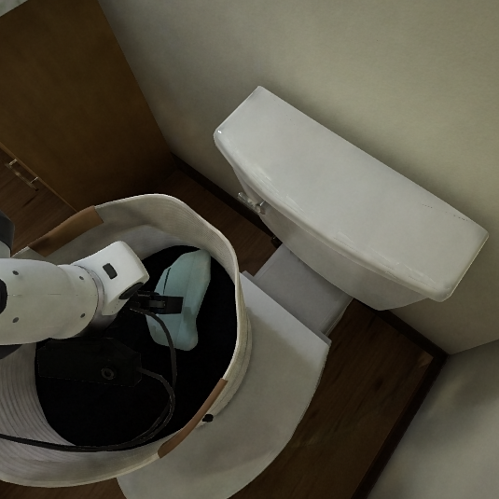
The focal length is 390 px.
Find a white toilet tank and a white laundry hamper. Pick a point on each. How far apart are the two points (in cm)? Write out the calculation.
White toilet tank: pixel (321, 198), depth ≈ 64.0 cm
White laundry hamper: pixel (94, 228), depth ≈ 67.0 cm
Gap across the image ≈ 39.2 cm
Depth gap = 67.0 − 64.0 = 3.0 cm
Total distance = √(gap across the image² + depth gap²) = √(39.2² + 3.0²) = 39.3 cm
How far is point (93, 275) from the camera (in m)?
0.47
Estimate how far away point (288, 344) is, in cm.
89.0
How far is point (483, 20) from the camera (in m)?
0.41
